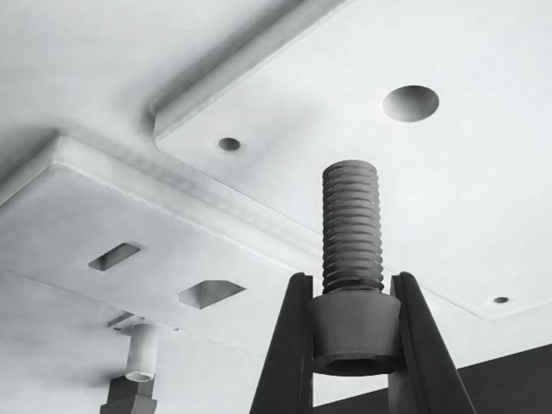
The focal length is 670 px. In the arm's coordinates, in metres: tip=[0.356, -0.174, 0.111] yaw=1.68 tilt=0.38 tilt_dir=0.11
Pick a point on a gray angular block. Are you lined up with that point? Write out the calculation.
Gray angular block: pixel (134, 407)
Where the gripper would land: (348, 128)
Offset right in the picture ≈ -0.067 m
Offset up in the picture ≈ -0.148 m
Picture right, in the arm's axes = (cos(yaw), sin(yaw)) = (cos(1.68), sin(1.68)) = (-0.109, 0.994)
Picture up, in the arm's axes = (-sin(yaw), cos(yaw)) = (-0.994, -0.109)
Move = offset right · picture right + offset up · picture up = -0.067 · (-0.109, 0.994) + (-0.148) · (-0.994, -0.109) = (0.154, -0.050) m
Target = tip + move = (0.356, -0.174) + (0.154, -0.050) = (0.510, -0.224) m
Length of the move = √(0.154² + (-0.050)²) = 0.162 m
Lined up (within 0.02 m)? 0.162 ≥ 0.02, so no
